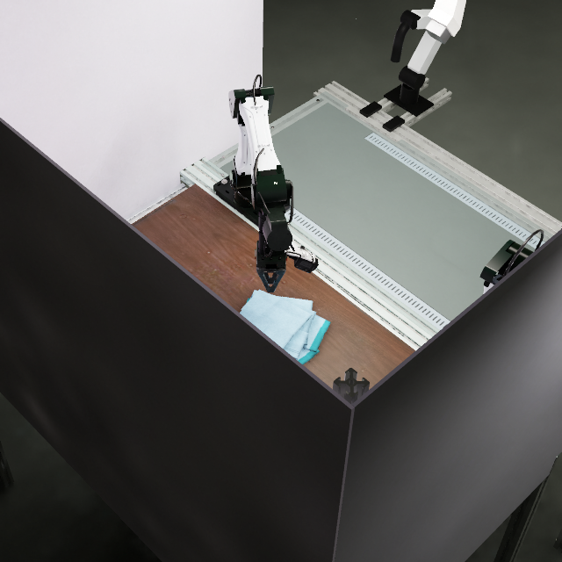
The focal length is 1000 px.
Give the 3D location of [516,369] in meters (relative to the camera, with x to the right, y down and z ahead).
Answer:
(0.357, 0.134, 1.511)

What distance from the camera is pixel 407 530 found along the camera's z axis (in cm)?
157.4

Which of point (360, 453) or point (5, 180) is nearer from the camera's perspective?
point (360, 453)

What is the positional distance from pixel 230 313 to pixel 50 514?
6.179 ft

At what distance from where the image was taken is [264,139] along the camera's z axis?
2205 mm

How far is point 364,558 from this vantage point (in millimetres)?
1484

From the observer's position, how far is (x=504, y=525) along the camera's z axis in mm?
2878

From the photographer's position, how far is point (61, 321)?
1.700 meters

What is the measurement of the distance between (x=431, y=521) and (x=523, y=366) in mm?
319

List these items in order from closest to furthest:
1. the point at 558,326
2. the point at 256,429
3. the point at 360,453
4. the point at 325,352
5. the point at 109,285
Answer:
the point at 360,453 → the point at 256,429 → the point at 109,285 → the point at 558,326 → the point at 325,352

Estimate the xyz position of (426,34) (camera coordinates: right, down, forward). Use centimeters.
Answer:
(41.6, -70.4, 285.4)

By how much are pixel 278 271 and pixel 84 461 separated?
59.5 centimetres

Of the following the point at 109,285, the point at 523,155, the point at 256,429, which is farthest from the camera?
the point at 523,155

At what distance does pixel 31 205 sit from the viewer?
4.971 ft

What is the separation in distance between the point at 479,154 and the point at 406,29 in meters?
1.357

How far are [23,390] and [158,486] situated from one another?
1.665ft

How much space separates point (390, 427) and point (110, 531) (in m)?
1.802

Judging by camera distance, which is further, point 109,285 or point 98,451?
point 98,451

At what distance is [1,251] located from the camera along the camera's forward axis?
1.745 meters

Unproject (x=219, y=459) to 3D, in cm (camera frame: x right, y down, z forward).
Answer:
(-9.1, 26.6, 148.7)

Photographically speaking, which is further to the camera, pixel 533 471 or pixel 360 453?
pixel 533 471

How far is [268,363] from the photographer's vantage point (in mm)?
1198

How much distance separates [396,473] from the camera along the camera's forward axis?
1.362m
